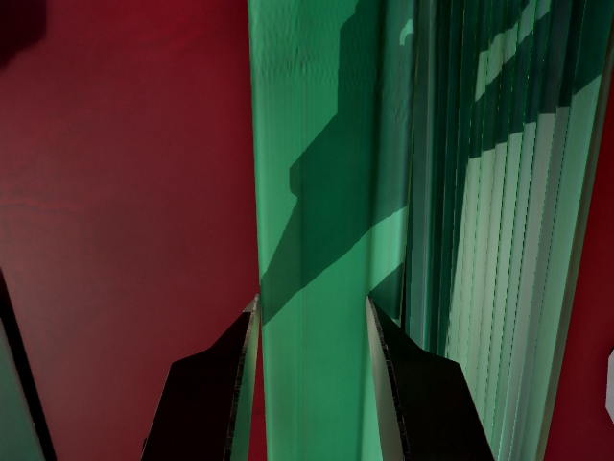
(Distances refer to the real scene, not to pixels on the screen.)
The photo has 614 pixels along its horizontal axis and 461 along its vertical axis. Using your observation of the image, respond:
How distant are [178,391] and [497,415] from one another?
12.7cm

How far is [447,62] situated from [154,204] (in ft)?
0.25

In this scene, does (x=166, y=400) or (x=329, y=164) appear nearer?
(x=166, y=400)

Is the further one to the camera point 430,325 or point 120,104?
point 430,325

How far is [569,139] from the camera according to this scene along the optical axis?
0.514ft

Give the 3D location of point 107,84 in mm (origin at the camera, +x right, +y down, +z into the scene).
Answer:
(-44, -33, 140)

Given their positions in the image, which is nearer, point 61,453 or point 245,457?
point 245,457

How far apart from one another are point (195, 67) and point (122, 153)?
26mm

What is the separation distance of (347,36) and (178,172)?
58mm

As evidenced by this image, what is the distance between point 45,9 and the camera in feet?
0.43

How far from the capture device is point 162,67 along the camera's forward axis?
140 mm

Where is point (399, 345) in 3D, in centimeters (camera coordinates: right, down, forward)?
(1.6, 2.0, 10.8)

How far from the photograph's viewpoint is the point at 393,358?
10.2 centimetres

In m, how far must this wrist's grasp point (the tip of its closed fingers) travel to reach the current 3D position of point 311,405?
0.03

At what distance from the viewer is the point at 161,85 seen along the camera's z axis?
14.2 centimetres

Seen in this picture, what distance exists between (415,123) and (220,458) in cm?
9.7

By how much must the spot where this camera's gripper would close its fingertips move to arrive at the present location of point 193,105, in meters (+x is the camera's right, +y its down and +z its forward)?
(-0.028, -0.045, 0.008)

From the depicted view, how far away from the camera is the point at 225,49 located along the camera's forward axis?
0.461ft

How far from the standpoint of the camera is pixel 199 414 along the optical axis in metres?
0.09

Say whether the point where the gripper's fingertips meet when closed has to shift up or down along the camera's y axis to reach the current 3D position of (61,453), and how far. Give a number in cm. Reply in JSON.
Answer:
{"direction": "down", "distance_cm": 4.8}

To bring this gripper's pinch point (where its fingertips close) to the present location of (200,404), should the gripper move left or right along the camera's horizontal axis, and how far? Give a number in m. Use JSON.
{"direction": "left", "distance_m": 0.017}

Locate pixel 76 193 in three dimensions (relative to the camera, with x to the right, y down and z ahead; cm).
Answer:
(-5.5, -0.9, 14.9)

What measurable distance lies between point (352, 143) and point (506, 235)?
0.207 ft

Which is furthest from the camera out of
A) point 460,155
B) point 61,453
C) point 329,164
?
point 61,453

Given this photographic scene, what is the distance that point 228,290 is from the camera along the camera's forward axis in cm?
16.6

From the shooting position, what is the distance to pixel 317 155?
121 millimetres

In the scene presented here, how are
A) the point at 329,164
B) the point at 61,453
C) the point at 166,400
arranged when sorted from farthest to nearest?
1. the point at 61,453
2. the point at 329,164
3. the point at 166,400
